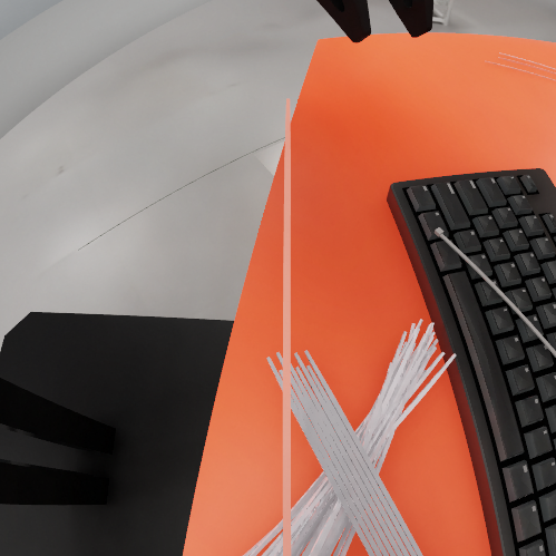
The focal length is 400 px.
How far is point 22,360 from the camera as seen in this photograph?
749 mm

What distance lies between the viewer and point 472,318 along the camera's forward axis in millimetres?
210

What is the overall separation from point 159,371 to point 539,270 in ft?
2.173

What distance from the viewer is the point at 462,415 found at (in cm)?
19.8

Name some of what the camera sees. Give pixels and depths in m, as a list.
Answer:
- cable tie (286,264): 0.124 m

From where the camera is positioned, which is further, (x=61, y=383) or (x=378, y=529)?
(x=61, y=383)

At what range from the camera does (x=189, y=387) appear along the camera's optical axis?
708 millimetres

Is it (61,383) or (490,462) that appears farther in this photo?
(61,383)

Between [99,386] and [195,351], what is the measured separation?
8.08 inches

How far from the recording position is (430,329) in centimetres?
20.6

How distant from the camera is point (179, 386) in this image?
0.710 metres

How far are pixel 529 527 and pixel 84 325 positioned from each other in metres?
0.831

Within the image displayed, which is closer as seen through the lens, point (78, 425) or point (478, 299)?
point (478, 299)

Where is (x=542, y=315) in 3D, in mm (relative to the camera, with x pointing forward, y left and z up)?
(208, -159, -17)

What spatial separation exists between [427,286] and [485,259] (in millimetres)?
42

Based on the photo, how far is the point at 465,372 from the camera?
19.9cm

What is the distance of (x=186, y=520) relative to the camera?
23.12 inches

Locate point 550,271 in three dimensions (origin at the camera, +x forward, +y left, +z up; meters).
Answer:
(0.219, -0.174, 0.012)
